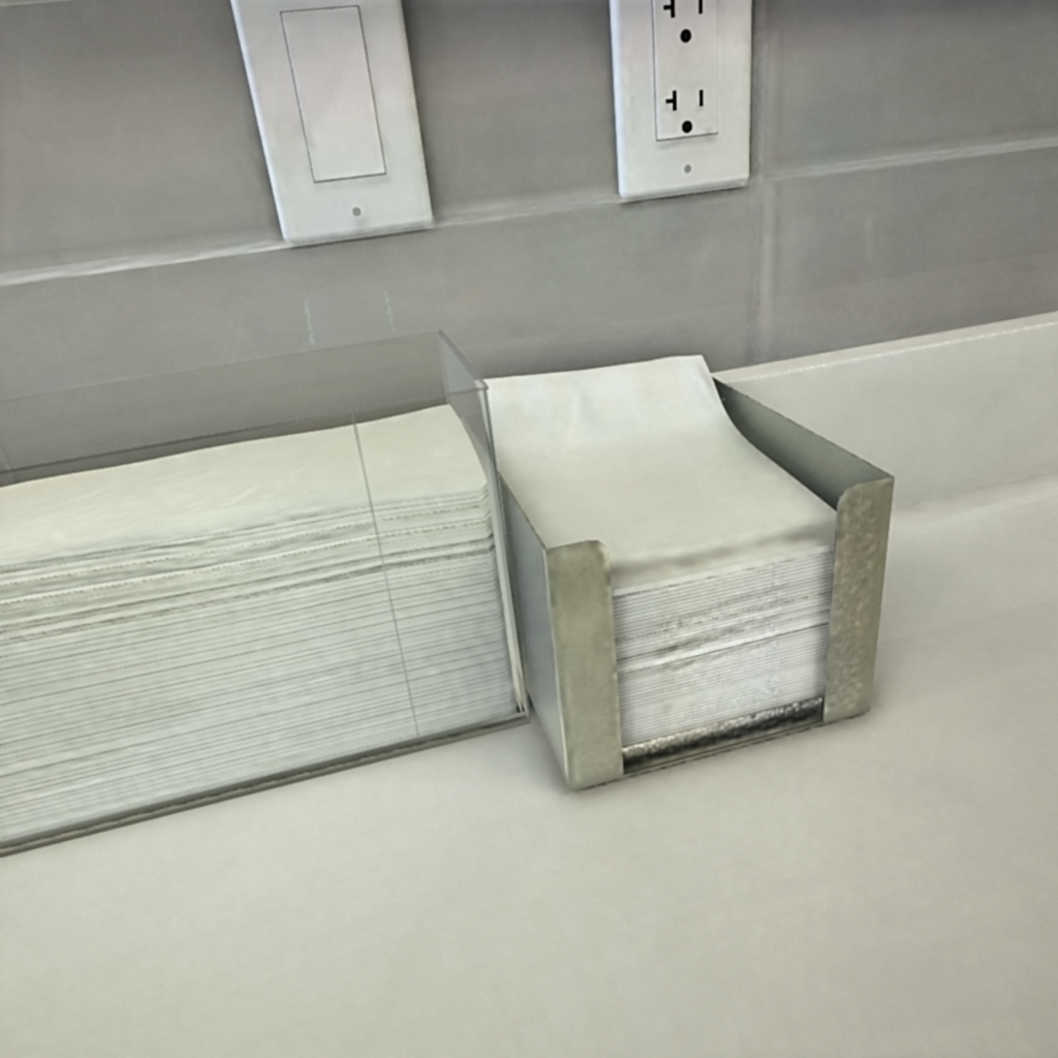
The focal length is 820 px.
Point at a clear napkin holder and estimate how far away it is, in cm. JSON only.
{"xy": [367, 540], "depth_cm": 31.5}
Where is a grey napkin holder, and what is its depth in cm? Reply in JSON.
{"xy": [579, 572], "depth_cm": 28.7}
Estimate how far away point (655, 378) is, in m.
0.418
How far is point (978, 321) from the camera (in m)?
0.504
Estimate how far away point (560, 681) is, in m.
0.305
